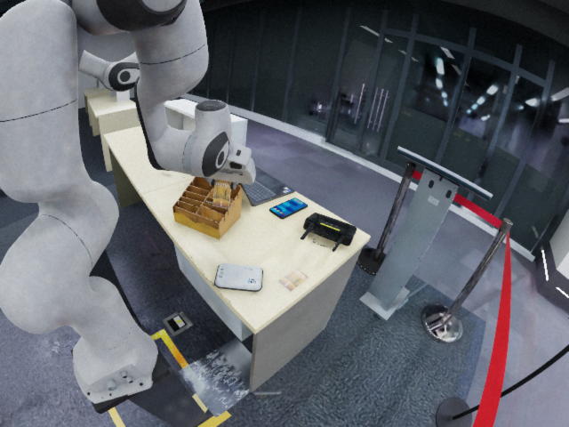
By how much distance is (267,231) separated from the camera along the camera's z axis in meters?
0.90

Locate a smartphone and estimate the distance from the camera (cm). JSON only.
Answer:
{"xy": [284, 207], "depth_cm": 103.5}

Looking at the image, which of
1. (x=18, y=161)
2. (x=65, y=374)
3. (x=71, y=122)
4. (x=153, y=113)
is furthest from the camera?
(x=65, y=374)

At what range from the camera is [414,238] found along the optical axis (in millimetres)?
1272

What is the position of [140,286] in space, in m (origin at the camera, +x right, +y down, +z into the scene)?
(-0.938, 0.473, 1.406)

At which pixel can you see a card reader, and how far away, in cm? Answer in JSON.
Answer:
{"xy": [250, 274], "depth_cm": 69.6}

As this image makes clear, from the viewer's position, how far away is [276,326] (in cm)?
70.9

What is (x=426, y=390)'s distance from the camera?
1027 mm

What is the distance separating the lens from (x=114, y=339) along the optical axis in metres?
0.31

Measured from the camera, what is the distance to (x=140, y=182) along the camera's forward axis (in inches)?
42.03

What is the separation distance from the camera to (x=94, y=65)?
0.51 m

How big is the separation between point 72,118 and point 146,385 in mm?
499

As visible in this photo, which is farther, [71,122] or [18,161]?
[71,122]

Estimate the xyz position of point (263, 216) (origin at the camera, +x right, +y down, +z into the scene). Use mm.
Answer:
(-82, 12, 978)

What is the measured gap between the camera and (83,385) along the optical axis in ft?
1.05

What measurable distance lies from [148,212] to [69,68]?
85.90 inches

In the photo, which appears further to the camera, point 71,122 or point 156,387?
point 156,387

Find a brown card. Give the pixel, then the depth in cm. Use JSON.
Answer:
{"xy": [288, 282], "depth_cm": 71.6}

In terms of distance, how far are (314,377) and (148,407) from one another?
2.944 ft

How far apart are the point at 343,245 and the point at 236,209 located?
0.41 m
